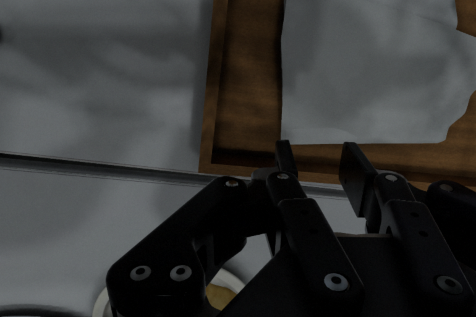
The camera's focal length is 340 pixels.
Question: The white paper napkin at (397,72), relative to the gripper: left side or right side?
Answer: right

Question: In a straight line, how far is the point at (126,161) from the fingertips? (Unit: mm)
Answer: roughly 148 mm

Question: Which gripper-frame move puts the fingers right at the point at (57,63)? (Unit: mm)
Answer: left by 157 mm, up by 37 mm, forward by 65 mm

Question: How much reach is still needed along the approach axis to get level with the white paper napkin? (Unit: mm)
Answer: roughly 65 mm

Question: Does the point at (347,80) appear on the left or right relative to the tool tip?
Answer: right

Question: How far ahead of the fingertips, in the direction they point, is the point at (347,80)? (Unit: mm)
Answer: roughly 64 mm

